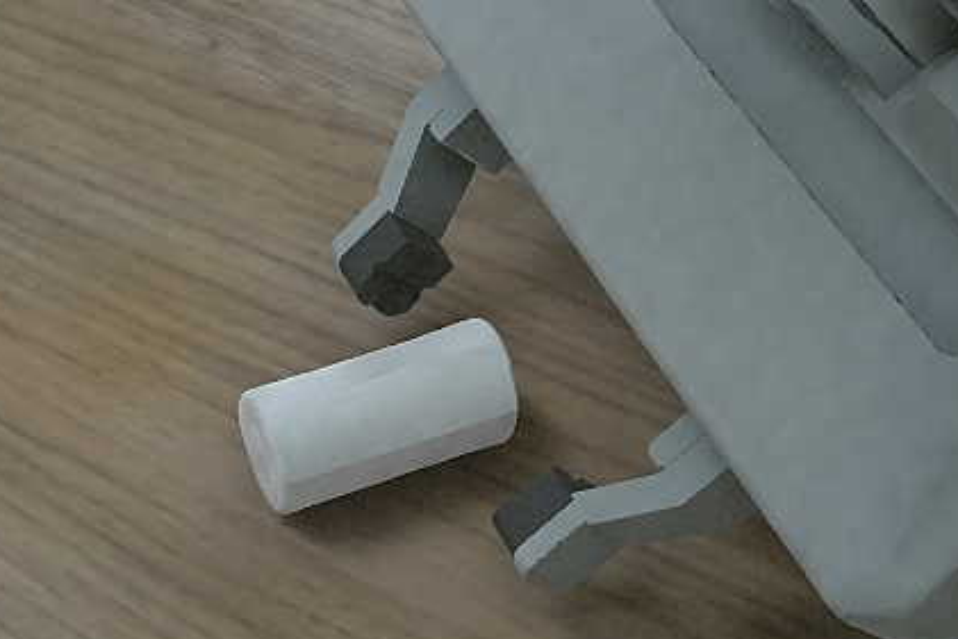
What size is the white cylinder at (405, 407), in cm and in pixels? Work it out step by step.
Physical span ~ 5.7 cm
Endpoints: (250, 457), (514, 373)
Apparent span = sqrt((514 - 250)**2 + (457 - 373)**2) = 277 px
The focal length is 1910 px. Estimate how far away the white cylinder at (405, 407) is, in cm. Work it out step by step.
Distance from the camera = focal length * physical span / apparent span = 1910 * 5.7 / 277 = 39.3 cm
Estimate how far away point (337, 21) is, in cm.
49.7
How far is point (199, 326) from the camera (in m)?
0.443
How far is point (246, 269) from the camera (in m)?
0.452
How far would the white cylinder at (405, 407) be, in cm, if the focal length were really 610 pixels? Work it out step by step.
Distance from the camera = focal length * physical span / apparent span = 610 * 5.7 / 277 = 12.6 cm
